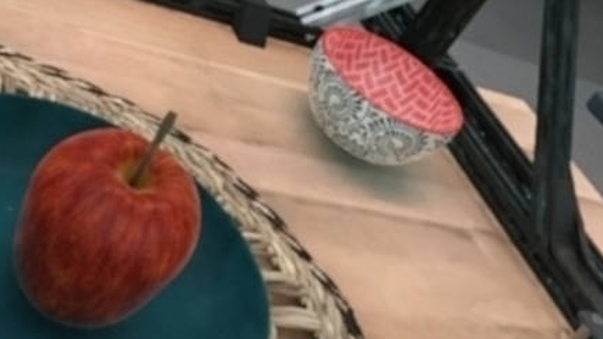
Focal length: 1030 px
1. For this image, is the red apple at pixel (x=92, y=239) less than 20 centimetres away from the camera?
no
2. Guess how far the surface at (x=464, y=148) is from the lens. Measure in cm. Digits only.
83.4
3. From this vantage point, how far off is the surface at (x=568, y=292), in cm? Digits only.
73.5
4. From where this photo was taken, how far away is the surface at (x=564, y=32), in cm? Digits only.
77.4
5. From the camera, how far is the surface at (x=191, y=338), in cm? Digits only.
49.2
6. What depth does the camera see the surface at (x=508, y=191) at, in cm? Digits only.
79.9
